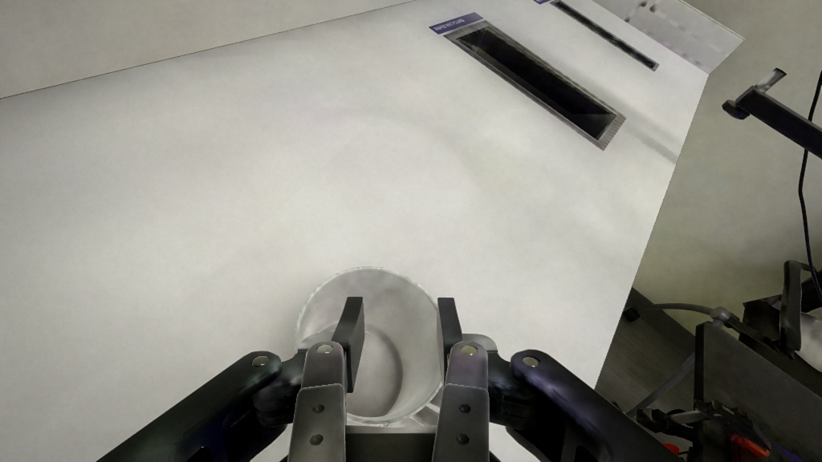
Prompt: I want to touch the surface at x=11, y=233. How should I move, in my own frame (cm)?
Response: left by 29.2 centimetres / up by 0.6 centimetres / forward by 11.0 centimetres

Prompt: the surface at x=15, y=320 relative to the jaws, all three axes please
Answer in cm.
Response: left by 25.8 centimetres / down by 4.1 centimetres / forward by 6.6 centimetres

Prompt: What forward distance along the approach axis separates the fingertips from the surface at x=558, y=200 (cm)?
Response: around 33.4 centimetres

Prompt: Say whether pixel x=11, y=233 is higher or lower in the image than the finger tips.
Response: higher

